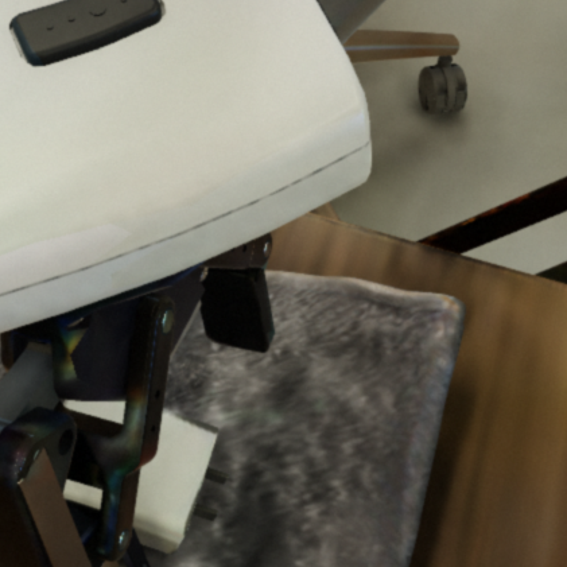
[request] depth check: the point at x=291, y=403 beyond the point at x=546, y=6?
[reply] No
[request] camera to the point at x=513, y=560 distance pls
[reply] It's about 385 millimeters away.
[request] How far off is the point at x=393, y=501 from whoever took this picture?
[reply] Looks like 361 millimeters.
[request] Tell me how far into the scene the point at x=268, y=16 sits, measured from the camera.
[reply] Looks like 163 millimeters.
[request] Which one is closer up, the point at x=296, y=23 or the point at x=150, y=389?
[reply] The point at x=296, y=23 sits closer.
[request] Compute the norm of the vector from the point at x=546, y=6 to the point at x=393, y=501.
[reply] It's about 1419 millimeters.
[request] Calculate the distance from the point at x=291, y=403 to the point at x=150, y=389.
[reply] It comes to 118 millimeters.
